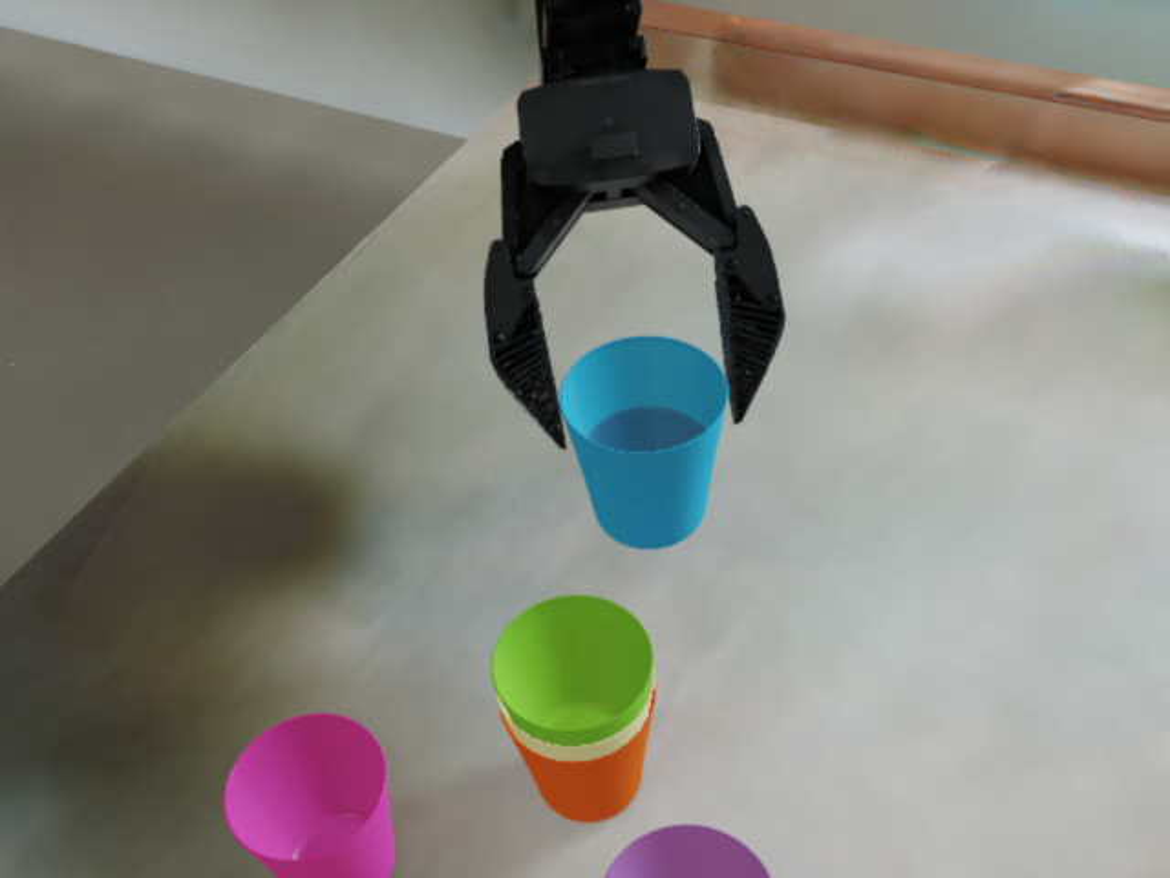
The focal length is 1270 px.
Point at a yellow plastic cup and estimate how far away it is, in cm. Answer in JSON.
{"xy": [587, 754], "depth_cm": 60.4}
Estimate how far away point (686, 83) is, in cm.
57.5
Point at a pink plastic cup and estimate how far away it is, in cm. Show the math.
Location: (308, 776)
Edges: (224, 795), (388, 795)
Apparent span = 388 - 224 = 164 px
Physical span: about 8.1 cm
Depth = focal length * physical span / apparent span = 1270 * 8.1 / 164 = 62.7 cm
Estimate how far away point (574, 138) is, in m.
0.571
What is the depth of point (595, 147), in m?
0.569
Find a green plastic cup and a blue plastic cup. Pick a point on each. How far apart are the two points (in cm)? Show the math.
Green plastic cup: at (540, 672), depth: about 66.4 cm
Blue plastic cup: at (626, 430), depth: about 63.2 cm
Difference in the image plane: about 13.3 cm
Depth difference = 66.4 - 63.2 = 3.2 cm
Straight-line distance = sqrt(difference in the image plane^2 + depth difference^2) = sqrt(13.3^2 + 3.2^2) = 13.7 cm
